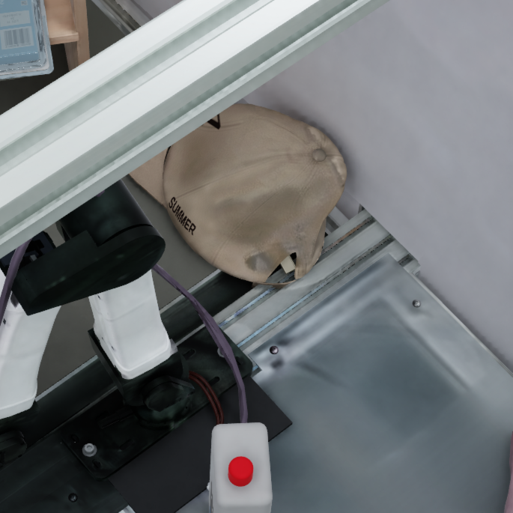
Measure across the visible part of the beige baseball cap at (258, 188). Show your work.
True size ≈ 18.4 cm
Edge pixels: (190, 246), (324, 133)
Size in pixels = √((324 − 190)² + (246 − 133)²) = 175 px
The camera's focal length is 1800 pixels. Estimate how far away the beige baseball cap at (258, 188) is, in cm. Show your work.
Depth = focal length × true size ÷ size in pixels = 1800 × 18.4 ÷ 175 = 189.3 cm
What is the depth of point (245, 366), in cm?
182.2
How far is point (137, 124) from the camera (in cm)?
78.9
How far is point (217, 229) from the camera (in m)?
1.869
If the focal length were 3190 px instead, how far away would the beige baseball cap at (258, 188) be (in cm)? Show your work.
Depth = focal length × true size ÷ size in pixels = 3190 × 18.4 ÷ 175 = 335.4 cm
